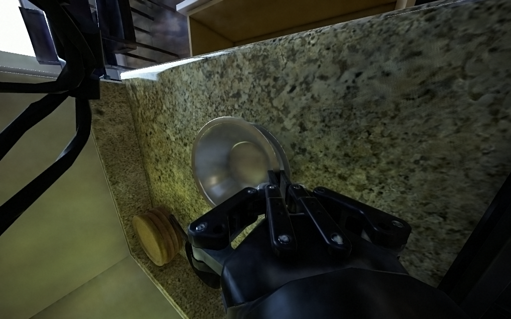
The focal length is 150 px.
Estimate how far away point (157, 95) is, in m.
0.38
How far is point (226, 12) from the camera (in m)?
0.49
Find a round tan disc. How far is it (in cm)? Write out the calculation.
Location: (150, 242)
Endpoints: (138, 214), (163, 264)
Span in pixels = √((163 − 138)² + (264 − 214)²) = 56 px
Real span ≈ 18.0 cm
Distance = focal length × real span ÷ span in pixels = 150 × 18.0 ÷ 56 = 48.2 cm
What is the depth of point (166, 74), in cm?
34.3
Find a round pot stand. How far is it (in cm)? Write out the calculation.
Location: (165, 239)
Endpoints: (151, 212), (171, 259)
Span in pixels = √((171 − 151)² + (259 − 212)²) = 51 px
Real span ≈ 16.9 cm
Distance = focal length × real span ÷ span in pixels = 150 × 16.9 ÷ 51 = 49.7 cm
